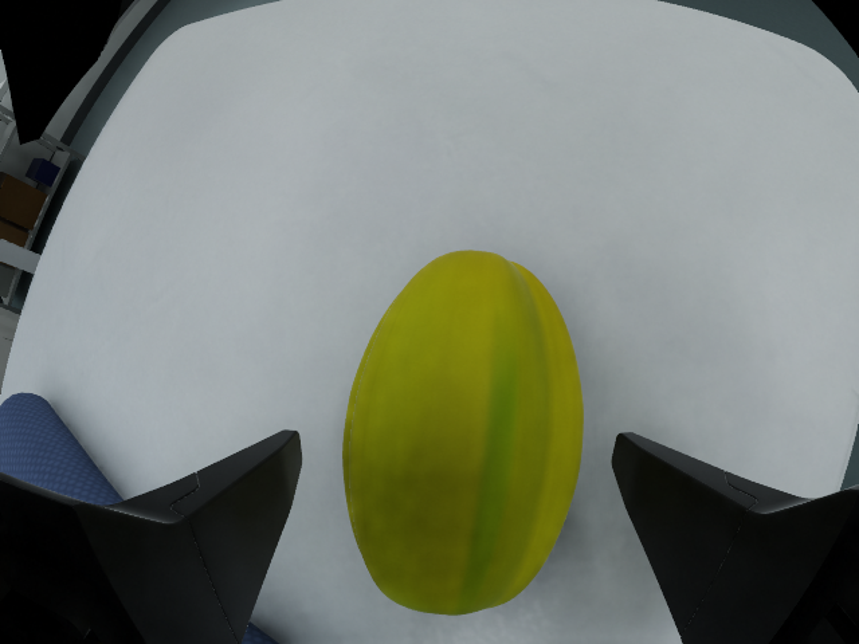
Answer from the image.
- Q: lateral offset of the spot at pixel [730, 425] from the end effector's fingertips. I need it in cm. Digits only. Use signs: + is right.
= 9.5
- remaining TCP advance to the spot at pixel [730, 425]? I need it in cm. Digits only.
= 1.1
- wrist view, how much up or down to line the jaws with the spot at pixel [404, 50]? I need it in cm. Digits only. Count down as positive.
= -15.5
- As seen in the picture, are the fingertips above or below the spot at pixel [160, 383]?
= below
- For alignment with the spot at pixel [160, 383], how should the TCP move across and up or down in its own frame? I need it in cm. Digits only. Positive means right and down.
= (-15.6, 2.3)
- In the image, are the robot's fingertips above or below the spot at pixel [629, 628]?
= above
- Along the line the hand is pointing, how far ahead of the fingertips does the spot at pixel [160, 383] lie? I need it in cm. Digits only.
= 9.3
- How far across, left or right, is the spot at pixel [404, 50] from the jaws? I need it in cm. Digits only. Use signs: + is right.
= -2.2
